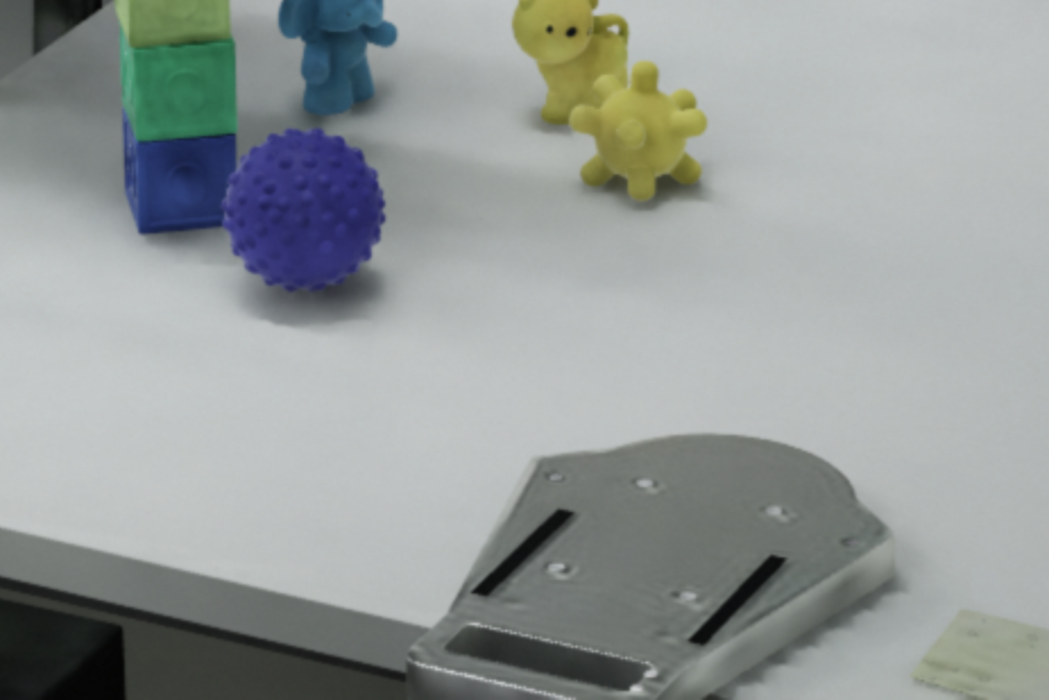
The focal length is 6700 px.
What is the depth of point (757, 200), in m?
3.589
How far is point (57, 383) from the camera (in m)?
3.409
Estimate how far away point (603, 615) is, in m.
3.115
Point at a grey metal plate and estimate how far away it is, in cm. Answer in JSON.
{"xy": [612, 558], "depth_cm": 316.7}
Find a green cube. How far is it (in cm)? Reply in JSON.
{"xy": [189, 87], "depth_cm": 354.3}
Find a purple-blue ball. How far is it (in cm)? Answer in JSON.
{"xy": [320, 207], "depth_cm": 345.2}
